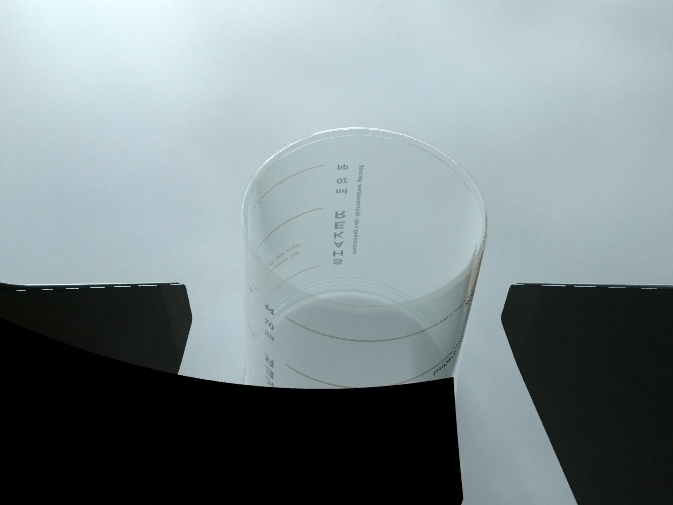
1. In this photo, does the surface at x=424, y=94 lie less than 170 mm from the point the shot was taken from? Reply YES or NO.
NO
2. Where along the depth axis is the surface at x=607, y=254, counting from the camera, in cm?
28.4 cm
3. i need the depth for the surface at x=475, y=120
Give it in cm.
35.3 cm
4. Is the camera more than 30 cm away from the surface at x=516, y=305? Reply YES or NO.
NO
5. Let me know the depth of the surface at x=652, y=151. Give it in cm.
33.6 cm
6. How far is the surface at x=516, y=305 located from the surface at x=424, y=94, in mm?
279 mm
